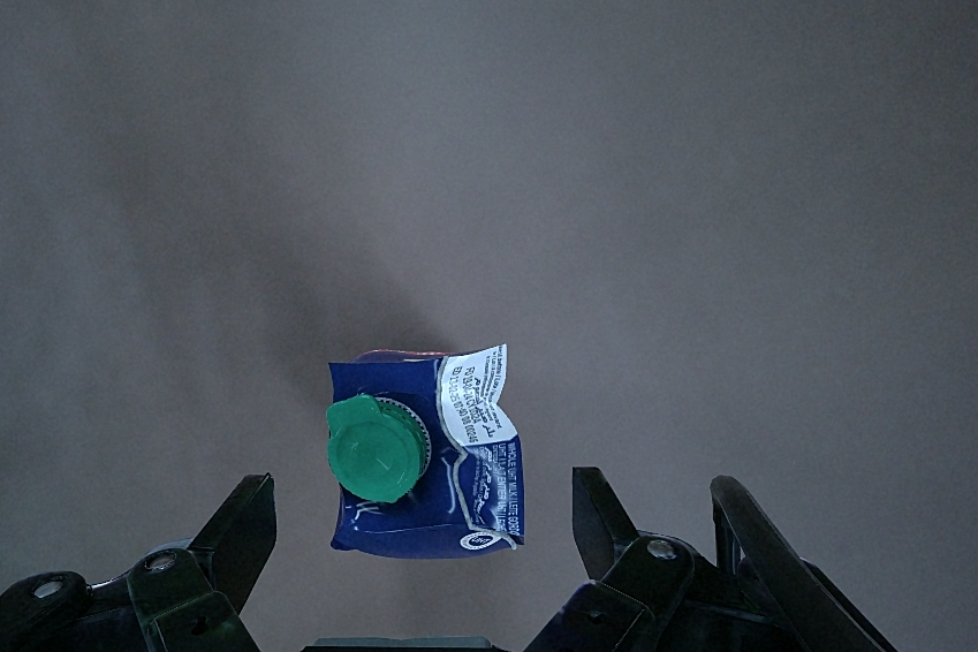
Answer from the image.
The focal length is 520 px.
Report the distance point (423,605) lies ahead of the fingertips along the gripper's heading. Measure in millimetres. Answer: 170 millimetres
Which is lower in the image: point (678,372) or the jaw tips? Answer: the jaw tips
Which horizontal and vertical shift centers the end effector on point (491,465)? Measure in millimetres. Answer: right 20 millimetres; up 3 millimetres
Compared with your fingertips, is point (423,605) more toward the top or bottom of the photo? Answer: bottom
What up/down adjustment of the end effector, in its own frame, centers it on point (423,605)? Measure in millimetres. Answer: down 178 millimetres
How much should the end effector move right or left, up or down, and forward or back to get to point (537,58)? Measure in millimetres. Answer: right 70 millimetres; up 206 millimetres; forward 276 millimetres
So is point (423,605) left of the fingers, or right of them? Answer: left
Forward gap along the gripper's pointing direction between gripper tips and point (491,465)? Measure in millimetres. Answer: 8 millimetres
